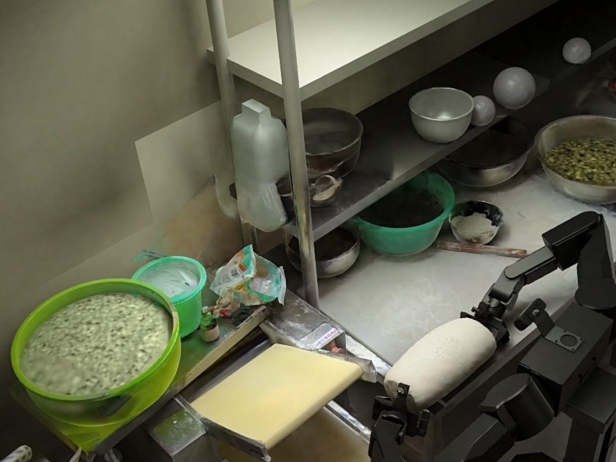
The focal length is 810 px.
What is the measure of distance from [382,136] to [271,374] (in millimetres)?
929

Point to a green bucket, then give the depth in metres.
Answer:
(183, 308), 2.227 metres

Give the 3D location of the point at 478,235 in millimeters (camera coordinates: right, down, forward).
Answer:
(557, 16, 2636)

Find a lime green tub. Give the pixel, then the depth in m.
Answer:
[159, 374], 1.993 m

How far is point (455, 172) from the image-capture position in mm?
2884

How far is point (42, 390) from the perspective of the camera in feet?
6.329

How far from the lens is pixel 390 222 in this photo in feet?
8.829

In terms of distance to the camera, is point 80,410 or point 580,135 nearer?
point 80,410

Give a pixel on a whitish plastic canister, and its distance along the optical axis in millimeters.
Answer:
[266,168], 2174 millimeters

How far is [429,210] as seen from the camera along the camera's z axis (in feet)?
8.940

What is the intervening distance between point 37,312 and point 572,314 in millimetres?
1371

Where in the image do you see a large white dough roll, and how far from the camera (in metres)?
[447,369], 2.137 metres

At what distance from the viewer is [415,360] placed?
84.61 inches

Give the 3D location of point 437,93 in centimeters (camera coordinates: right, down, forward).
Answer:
(43.0, -45.5, 268.5)

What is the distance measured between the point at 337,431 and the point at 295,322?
326 millimetres

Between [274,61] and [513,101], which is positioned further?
[513,101]

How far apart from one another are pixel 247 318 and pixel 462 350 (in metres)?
0.610

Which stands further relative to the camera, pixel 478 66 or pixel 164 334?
pixel 478 66

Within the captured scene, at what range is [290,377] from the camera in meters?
2.102

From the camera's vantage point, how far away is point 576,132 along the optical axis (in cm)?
303.7

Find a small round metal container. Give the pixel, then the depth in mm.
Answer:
[471,239], 2656 mm

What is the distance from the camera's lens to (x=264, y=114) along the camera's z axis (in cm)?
212.3
